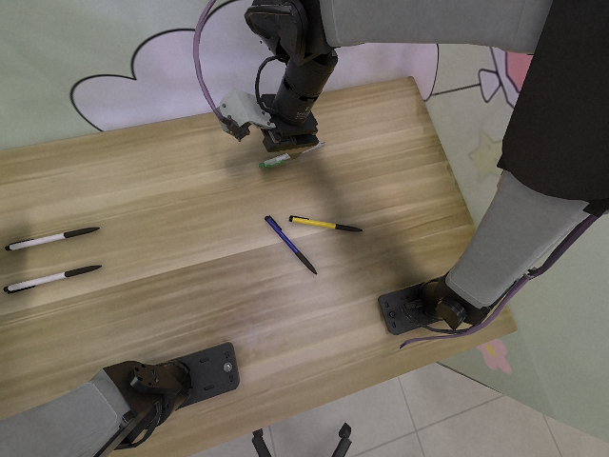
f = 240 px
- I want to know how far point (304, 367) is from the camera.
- 16in.
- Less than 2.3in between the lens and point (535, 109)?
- No.
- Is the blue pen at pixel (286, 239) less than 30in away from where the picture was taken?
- Yes.
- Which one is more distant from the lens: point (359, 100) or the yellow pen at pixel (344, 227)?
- Point (359, 100).
